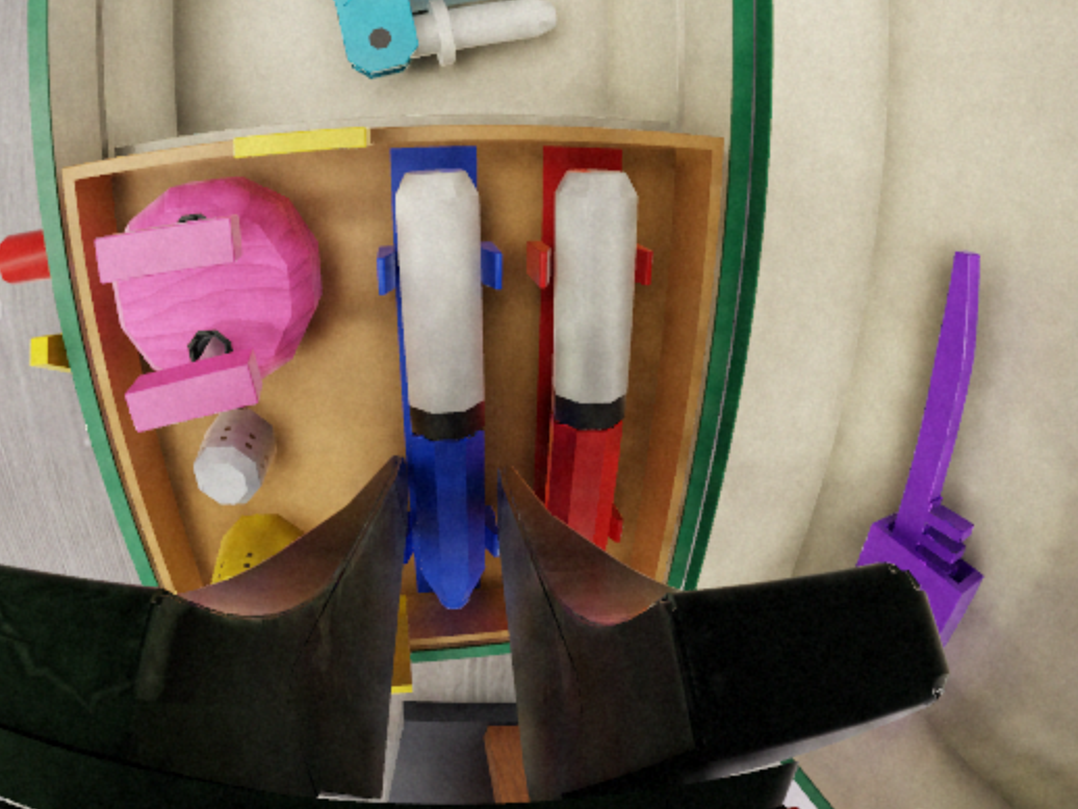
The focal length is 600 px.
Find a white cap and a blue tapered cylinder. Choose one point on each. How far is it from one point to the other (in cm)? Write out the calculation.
White cap: at (579, 335), depth ≈ 12.9 cm
Blue tapered cylinder: at (448, 572), depth ≈ 14.8 cm
Difference across the image ≈ 6.6 cm
Depth difference = 14.8 - 12.9 = 1.9 cm
Distance = √(difference across the image² + depth difference²) = √(6.6² + 1.9²) = 6.9 cm
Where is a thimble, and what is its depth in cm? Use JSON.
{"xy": [250, 454], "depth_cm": 12.9}
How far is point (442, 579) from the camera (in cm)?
14.8
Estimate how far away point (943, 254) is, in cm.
10.8
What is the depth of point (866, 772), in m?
0.10
